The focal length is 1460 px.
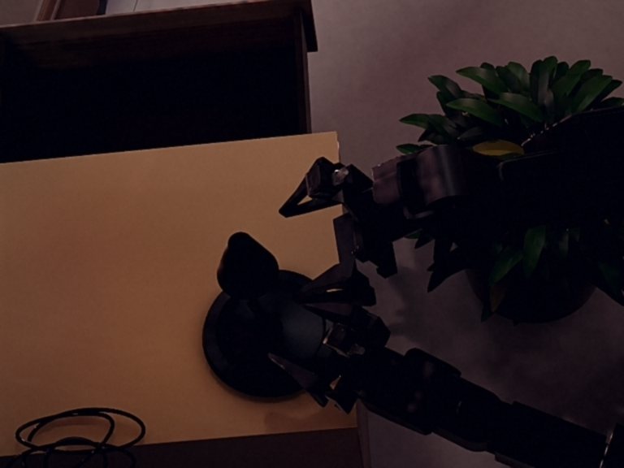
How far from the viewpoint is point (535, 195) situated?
1399 millimetres

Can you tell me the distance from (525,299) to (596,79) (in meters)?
0.304

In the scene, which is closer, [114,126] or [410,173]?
[410,173]

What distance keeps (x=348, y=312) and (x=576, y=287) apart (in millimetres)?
546

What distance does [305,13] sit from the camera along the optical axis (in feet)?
6.669

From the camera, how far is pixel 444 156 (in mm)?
1375

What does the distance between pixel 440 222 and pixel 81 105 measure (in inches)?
33.45

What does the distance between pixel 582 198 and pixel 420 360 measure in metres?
0.240

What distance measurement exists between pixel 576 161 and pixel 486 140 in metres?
0.503

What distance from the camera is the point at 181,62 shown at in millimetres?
2098

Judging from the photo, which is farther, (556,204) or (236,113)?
(236,113)

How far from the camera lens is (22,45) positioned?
2.058 m

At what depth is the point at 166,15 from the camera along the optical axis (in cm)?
203.4

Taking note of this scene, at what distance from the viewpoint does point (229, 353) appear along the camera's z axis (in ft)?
5.489

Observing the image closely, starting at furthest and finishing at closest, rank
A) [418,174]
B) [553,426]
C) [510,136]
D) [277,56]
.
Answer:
[277,56]
[510,136]
[553,426]
[418,174]

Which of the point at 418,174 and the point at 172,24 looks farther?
the point at 172,24

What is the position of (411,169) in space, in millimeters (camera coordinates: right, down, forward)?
(96, -62, 1411)

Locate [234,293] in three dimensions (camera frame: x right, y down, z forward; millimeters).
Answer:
(-78, 60, 1468)

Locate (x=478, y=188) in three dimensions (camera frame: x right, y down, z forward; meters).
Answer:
(0.156, -0.043, 1.371)

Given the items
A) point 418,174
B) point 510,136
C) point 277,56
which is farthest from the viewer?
point 277,56

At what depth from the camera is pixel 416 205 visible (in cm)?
139.4

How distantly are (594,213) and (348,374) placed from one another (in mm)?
305

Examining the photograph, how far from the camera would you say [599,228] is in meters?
1.938
